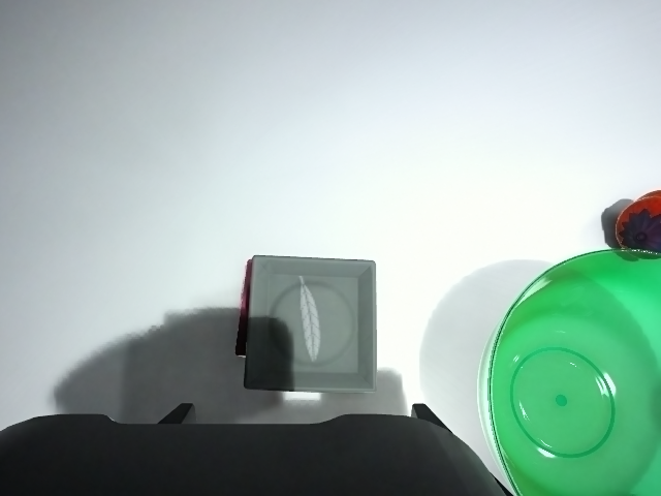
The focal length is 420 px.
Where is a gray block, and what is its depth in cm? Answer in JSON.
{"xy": [290, 313], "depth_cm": 17.6}
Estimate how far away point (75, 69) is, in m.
0.339
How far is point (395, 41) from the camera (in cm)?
34.9
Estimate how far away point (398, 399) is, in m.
0.268
